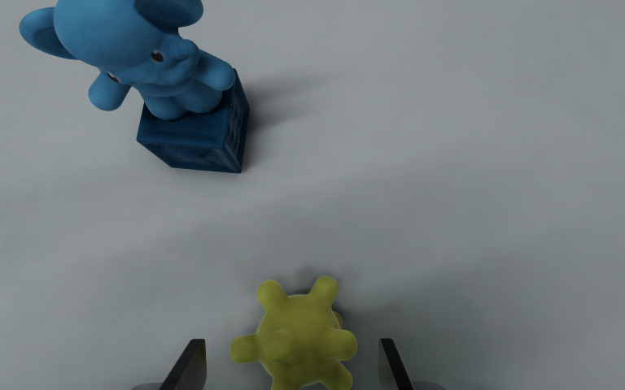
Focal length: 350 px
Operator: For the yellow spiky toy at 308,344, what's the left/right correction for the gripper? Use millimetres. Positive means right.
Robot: +7
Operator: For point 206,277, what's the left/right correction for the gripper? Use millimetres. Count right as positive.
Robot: -65
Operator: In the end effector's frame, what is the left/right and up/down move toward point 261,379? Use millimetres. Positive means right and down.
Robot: [-24, +54]
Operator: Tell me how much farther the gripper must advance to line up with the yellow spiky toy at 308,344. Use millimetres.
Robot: 10
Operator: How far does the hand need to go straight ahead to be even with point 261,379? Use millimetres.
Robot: 50
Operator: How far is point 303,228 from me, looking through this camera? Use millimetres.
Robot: 252
